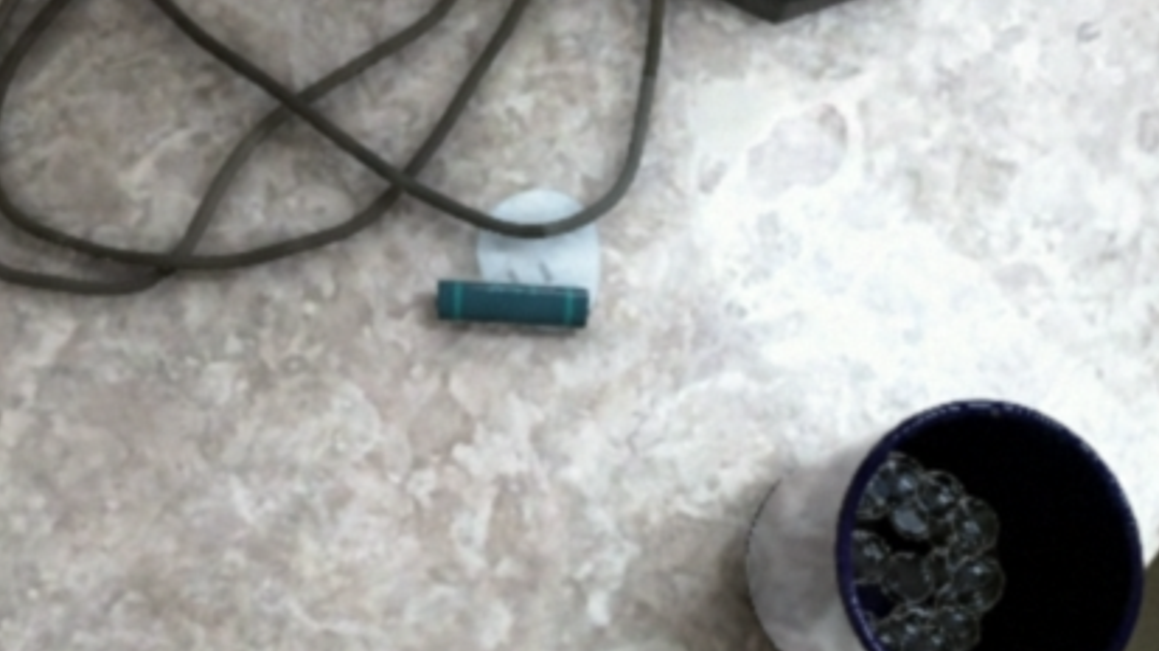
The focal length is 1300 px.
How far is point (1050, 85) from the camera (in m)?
0.468
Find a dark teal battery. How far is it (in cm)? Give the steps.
Position in the image: (517, 307)
Edges: (435, 300), (588, 308)
Size in the image = √((588 - 435)² + (308 - 300)²) = 153 px
Physical size ≈ 4.9 cm
Distance = focal length · physical size / size in the image = 1300 · 4.9 / 153 = 41.6 cm
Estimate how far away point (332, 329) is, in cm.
42.4
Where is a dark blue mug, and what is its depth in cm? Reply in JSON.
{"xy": [1050, 534], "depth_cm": 37.9}
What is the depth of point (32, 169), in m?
0.422
